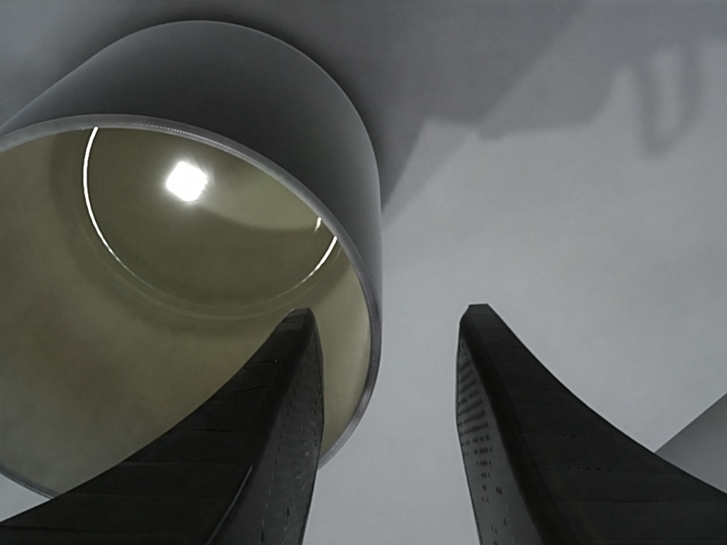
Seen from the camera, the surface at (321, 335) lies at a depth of seven inches.
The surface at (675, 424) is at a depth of ten inches.
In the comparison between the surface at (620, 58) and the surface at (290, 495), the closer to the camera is the surface at (290, 495).
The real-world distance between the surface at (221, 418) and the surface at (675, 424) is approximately nine inches.
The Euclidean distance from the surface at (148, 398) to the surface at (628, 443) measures five inches.
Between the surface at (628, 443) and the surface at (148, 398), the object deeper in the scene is the surface at (148, 398).
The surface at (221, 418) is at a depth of three inches.
